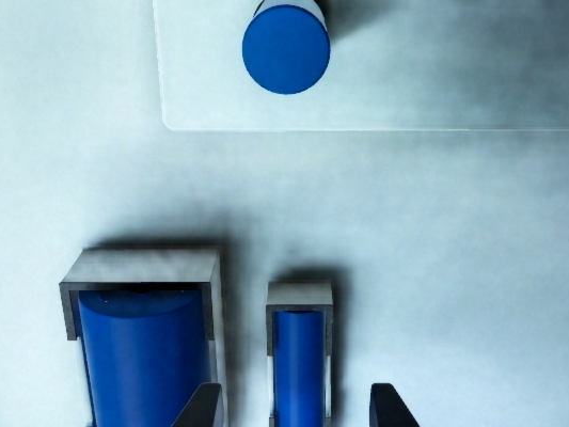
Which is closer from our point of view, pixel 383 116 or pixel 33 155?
pixel 383 116

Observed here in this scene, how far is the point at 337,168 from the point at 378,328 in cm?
5.2

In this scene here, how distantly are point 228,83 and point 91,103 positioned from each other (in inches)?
1.61

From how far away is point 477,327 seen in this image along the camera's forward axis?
20.0 centimetres

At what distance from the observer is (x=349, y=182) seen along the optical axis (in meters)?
0.184

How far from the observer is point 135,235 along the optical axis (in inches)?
7.52

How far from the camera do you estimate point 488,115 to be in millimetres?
162

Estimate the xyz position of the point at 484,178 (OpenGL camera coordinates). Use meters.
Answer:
(0.055, 0.009, -0.182)

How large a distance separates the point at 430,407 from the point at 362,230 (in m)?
0.066

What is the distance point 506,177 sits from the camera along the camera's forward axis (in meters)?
0.182

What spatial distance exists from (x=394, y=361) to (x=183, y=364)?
6.8cm

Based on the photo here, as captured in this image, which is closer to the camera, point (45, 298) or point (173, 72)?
point (173, 72)

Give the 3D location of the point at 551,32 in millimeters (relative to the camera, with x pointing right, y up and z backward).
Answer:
(62, 42, -154)

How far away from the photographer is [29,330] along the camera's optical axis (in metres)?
0.204

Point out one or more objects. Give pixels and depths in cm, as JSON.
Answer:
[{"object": "thin blue cylinder", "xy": [290, 389], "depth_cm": 19.3}]

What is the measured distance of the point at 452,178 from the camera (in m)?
0.182

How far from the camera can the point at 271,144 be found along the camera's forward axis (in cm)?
18.0

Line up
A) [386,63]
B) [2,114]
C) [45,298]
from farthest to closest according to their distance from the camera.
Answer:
[45,298], [2,114], [386,63]
